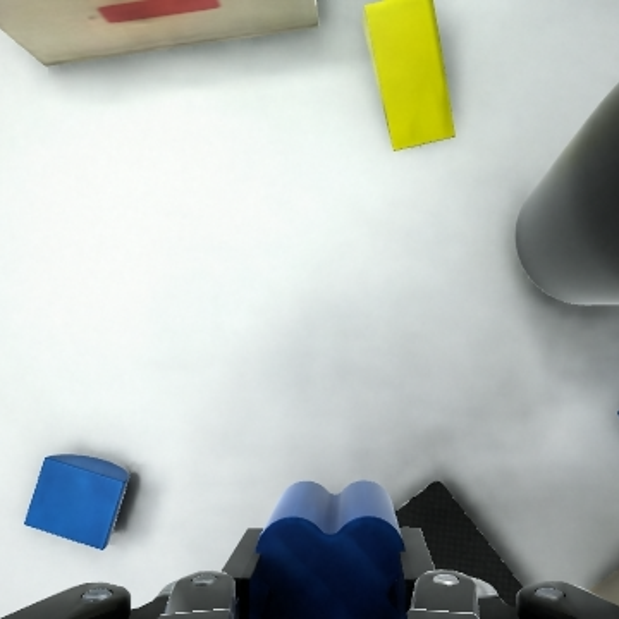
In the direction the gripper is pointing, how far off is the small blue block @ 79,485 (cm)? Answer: 8.2 centimeters or so.
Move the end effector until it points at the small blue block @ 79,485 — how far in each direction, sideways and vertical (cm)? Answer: I'd say 10.9 centimeters left and 0.2 centimeters up.
